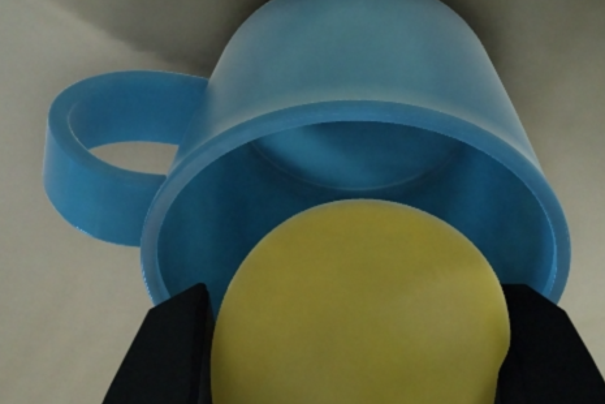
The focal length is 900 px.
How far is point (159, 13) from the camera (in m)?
0.140
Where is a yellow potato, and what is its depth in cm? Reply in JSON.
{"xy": [384, 295], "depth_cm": 9.0}
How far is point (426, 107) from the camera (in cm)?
10.4
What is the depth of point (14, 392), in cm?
21.3
